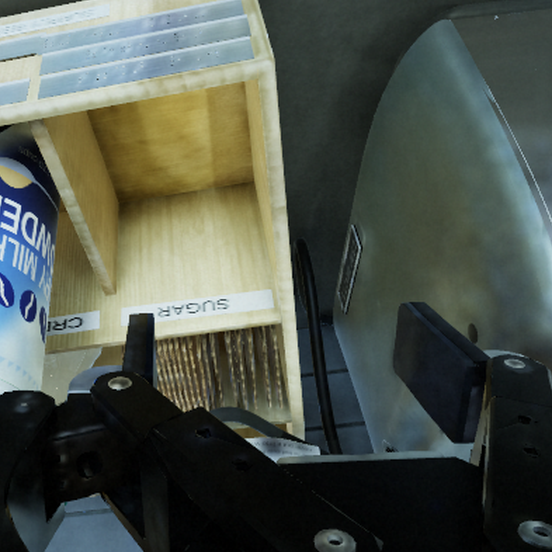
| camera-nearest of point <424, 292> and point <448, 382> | point <448, 382> |
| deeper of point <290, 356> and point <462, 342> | point <290, 356> |
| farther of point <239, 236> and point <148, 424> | point <239, 236> |
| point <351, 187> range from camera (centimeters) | 40.9 |
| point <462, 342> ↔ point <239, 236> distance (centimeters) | 21.3 |
